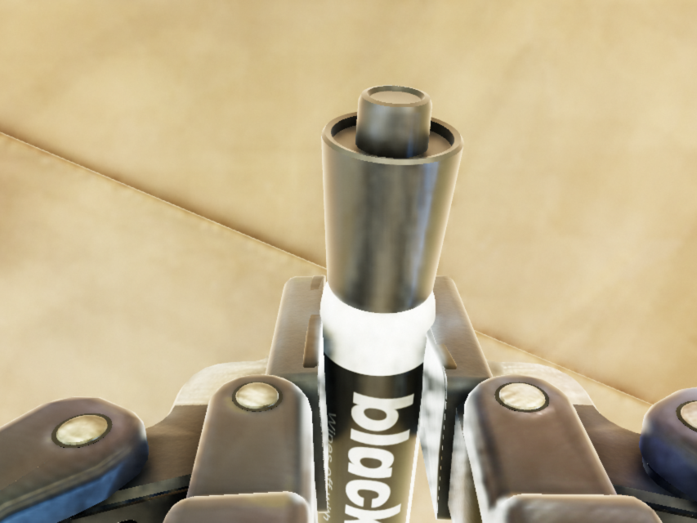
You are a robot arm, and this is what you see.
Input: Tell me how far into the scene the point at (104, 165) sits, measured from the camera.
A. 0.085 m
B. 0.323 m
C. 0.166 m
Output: C.
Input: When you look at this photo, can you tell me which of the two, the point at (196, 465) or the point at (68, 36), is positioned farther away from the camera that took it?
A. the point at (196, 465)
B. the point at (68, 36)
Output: B.
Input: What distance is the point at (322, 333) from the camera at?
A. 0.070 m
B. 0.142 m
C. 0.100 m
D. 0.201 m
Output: C.
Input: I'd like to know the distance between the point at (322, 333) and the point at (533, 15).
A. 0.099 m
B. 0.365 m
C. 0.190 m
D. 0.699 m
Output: A.
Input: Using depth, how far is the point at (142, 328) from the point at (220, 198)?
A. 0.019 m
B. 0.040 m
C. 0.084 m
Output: B.
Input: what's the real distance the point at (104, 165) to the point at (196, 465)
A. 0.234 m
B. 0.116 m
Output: B.
